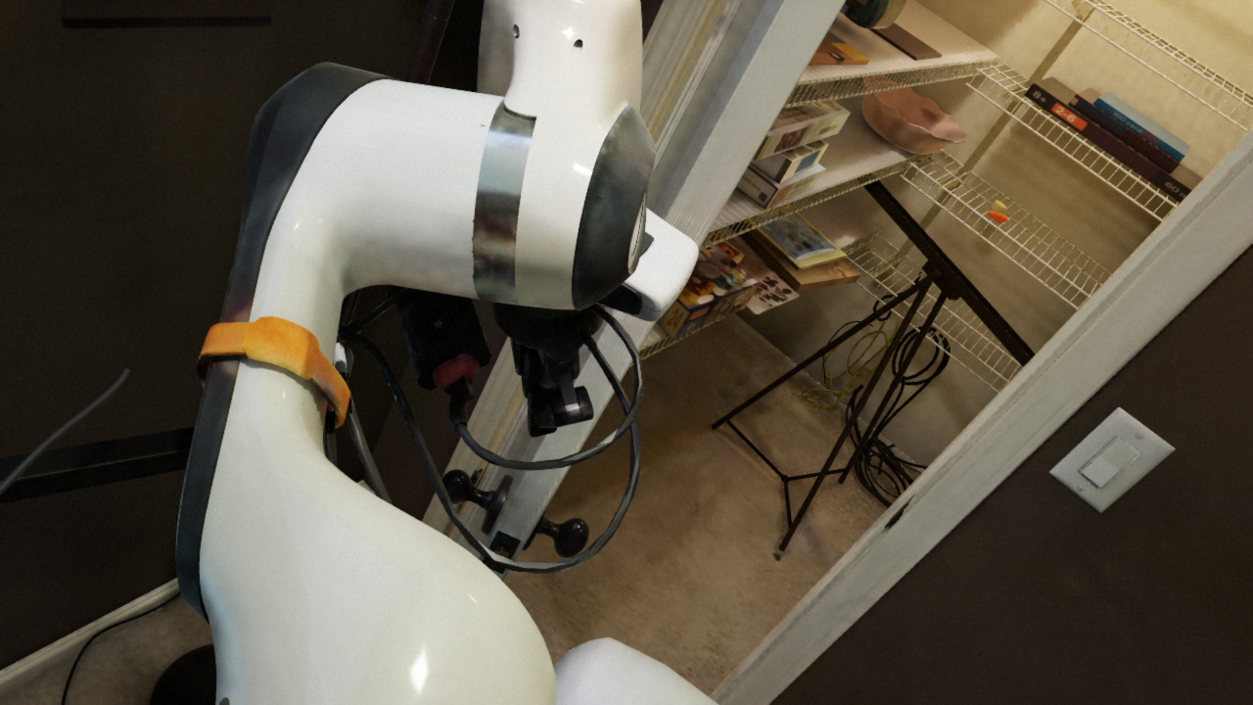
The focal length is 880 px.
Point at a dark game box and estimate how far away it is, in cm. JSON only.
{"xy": [1096, 116], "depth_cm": 213.2}
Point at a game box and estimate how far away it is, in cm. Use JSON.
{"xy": [766, 198], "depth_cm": 166.9}
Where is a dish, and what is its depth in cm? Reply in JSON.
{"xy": [891, 115], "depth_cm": 228.7}
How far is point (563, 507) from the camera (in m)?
2.21
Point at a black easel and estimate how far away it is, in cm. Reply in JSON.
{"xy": [936, 267], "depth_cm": 215.0}
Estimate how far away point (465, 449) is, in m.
1.69
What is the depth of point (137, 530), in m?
1.41
